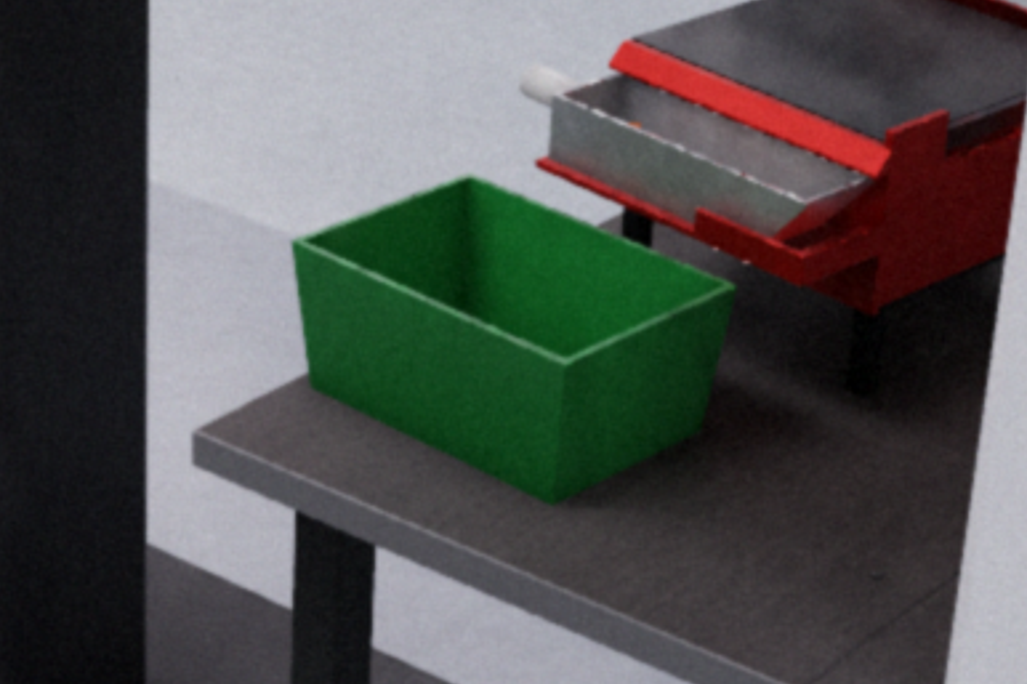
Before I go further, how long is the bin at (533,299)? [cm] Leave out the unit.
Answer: 21
